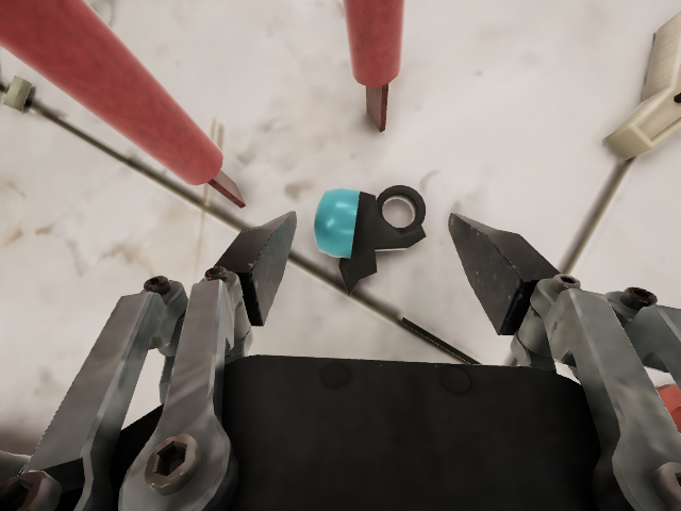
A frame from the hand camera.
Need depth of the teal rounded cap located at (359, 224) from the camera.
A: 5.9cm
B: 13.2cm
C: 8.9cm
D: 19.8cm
B

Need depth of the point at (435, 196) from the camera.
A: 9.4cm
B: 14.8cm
B

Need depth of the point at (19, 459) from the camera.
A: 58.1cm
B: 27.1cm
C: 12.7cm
C

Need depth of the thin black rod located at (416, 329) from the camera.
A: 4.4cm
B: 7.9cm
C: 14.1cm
C

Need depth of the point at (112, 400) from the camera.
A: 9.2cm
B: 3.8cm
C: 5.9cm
B

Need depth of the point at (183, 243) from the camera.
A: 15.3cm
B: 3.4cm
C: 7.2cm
A

